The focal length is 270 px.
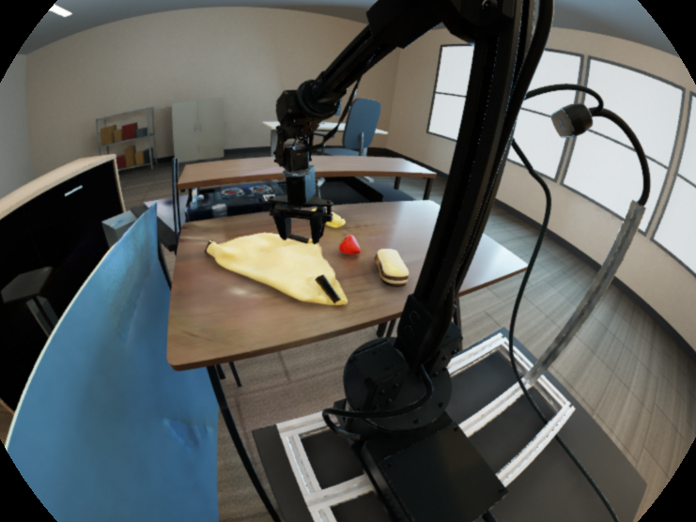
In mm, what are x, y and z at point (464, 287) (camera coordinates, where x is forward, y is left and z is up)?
(491, -228, -52)

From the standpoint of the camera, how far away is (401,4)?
103 millimetres

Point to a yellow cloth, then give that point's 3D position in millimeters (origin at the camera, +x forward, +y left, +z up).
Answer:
(296, 261), at (478, 93, -1)

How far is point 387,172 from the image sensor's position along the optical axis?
0.780 meters

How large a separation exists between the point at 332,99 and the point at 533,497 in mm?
518

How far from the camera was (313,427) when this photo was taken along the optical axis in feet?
0.850

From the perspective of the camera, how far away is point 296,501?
19.6 centimetres

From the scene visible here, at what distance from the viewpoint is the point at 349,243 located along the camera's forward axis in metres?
0.520

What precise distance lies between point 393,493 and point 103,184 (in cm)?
169.2

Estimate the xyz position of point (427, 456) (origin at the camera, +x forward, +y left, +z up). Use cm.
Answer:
(18.2, -6.9, -16.9)

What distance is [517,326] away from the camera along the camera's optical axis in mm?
1465

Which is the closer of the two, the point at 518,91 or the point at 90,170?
the point at 518,91

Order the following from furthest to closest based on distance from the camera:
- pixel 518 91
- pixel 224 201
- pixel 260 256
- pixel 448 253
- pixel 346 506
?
pixel 224 201
pixel 260 256
pixel 346 506
pixel 448 253
pixel 518 91

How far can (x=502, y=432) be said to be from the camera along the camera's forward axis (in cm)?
27.3

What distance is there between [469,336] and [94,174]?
2230 mm

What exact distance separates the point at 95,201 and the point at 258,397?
4.271 ft

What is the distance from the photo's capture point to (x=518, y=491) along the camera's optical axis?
0.643 ft

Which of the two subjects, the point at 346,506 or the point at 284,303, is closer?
the point at 346,506
